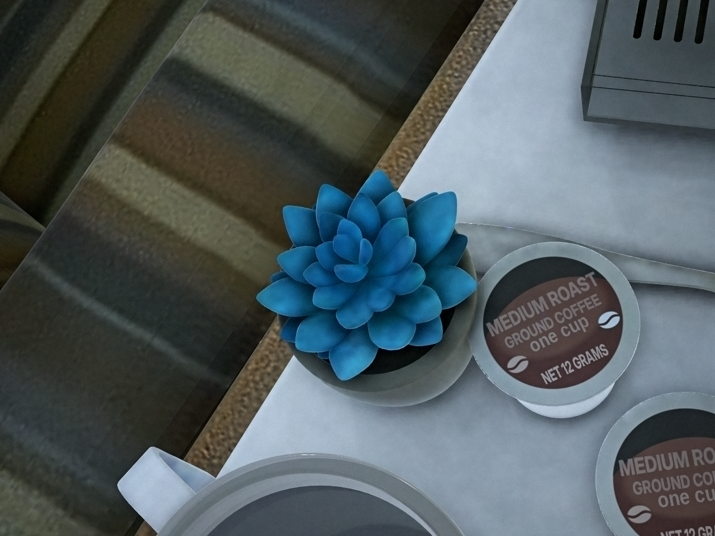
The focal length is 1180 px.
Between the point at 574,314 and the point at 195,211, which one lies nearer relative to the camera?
the point at 574,314

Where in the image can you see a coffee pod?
(536, 307)

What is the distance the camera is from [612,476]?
0.323m

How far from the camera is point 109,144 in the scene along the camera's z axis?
514 mm

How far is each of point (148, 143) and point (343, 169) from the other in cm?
8.4

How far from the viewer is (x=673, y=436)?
32.3 cm

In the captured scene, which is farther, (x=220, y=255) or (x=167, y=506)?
(x=220, y=255)

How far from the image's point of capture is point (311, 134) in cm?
49.2

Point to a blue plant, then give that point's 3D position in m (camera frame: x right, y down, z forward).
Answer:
(360, 304), at (0.001, 0.010, 0.326)

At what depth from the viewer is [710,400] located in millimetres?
325

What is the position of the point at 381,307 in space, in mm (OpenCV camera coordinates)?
(7, 11, 321)

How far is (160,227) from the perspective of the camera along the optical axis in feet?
1.597

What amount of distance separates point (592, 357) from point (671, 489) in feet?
0.139

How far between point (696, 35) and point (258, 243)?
0.629ft

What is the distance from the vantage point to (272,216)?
1.596ft

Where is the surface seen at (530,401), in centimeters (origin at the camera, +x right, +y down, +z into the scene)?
(4.9, 3.8, 33.5)

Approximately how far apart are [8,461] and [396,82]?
0.222 metres

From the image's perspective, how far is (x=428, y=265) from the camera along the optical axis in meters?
0.338
